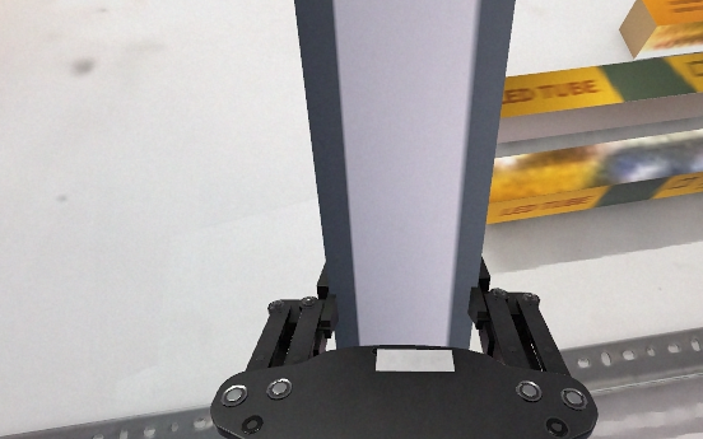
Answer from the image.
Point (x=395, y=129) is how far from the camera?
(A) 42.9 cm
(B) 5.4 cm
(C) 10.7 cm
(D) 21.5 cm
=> C
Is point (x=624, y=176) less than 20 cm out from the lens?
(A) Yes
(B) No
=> B
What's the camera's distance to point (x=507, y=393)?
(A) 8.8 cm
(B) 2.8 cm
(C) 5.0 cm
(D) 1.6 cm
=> A
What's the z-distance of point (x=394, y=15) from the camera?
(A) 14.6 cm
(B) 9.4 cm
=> B
